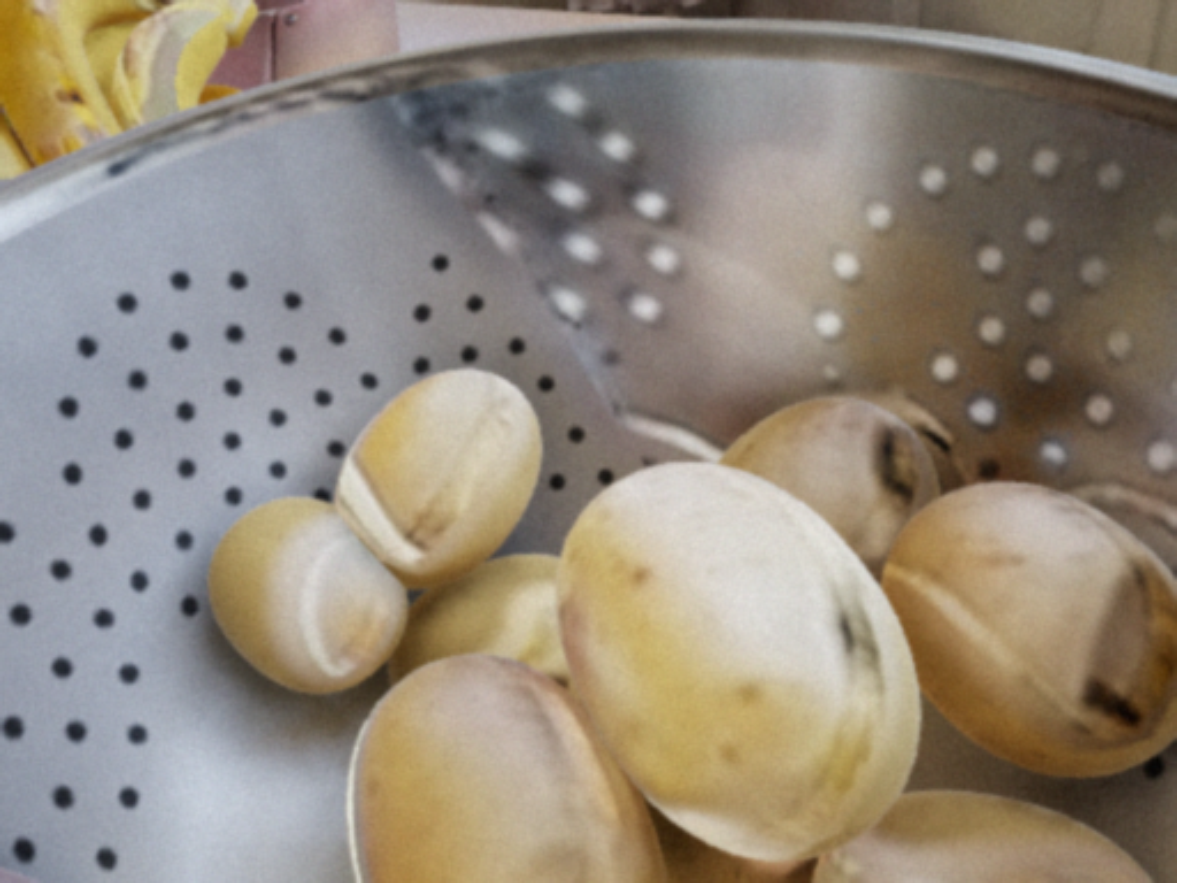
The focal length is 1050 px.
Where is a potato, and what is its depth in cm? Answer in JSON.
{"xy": [729, 624], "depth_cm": 12.3}
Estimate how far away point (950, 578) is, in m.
0.15
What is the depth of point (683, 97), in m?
0.21
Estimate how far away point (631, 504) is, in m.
0.14
